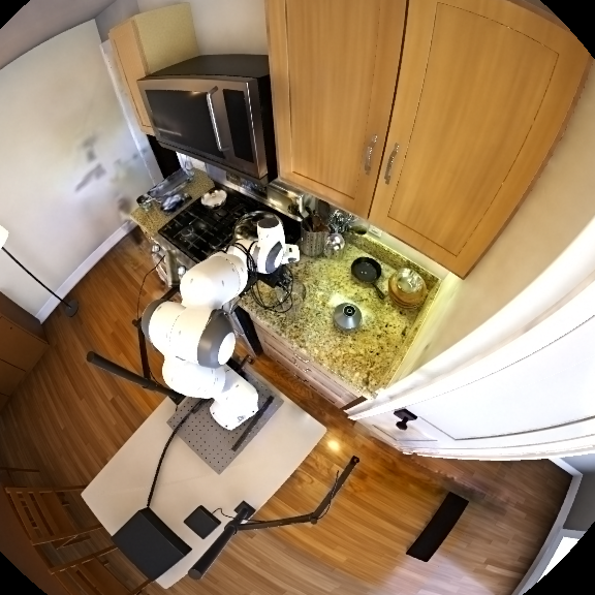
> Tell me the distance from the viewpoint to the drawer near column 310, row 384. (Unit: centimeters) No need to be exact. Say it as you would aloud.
One hundred seventy-five centimetres.
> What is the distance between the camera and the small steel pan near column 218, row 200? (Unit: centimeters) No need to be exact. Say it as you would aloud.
One hundred fifty-six centimetres.
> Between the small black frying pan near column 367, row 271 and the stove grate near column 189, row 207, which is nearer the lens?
The small black frying pan.
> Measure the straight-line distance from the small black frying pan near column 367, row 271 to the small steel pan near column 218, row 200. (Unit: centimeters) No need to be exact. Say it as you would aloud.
One hundred one centimetres.
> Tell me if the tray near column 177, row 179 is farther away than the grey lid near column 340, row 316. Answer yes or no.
Yes.
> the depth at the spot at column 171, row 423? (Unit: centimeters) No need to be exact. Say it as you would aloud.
One hundred centimetres.
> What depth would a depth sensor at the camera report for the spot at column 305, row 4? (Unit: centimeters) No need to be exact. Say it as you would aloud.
Thirty-five centimetres.
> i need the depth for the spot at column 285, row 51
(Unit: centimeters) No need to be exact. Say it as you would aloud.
Forty-nine centimetres.
